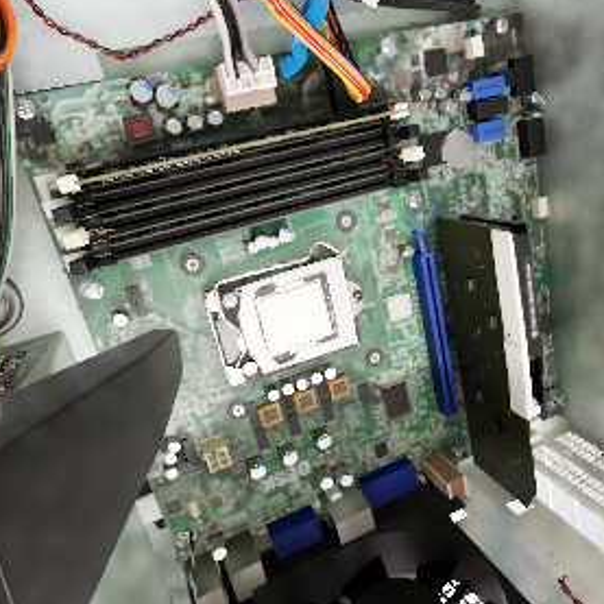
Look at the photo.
### What's the distance to the installed ram module near (147, 164) from the camera position? Report lengths in centimeters. Answer in JSON.
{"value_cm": 20.7}

### From the wrist cam's point of view, where is the installed ram module near (147, 164) relative to the gripper's aim, horizontally and vertically? Report lengths in centimeters. Answer in JSON. Positive means right and down.
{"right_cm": -9.0, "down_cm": -1.6}

### Is the processor chip near (284, 312) right of the gripper or left of it? Answer in JSON.
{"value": "left"}

### In this wrist-cam shot, is the spot at pixel (79, 114) right of the fingers? Answer in JSON.
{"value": false}

### Aligning with the spot at pixel (153, 496). Lateral correction? Vertical correction? Report lengths in centimeters. Answer in JSON. Use signs: + is right and down.
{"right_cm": -10.9, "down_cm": 14.2}

### Left of the end effector or right of it, where's the spot at pixel (347, 278)? Answer in JSON.
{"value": "left"}

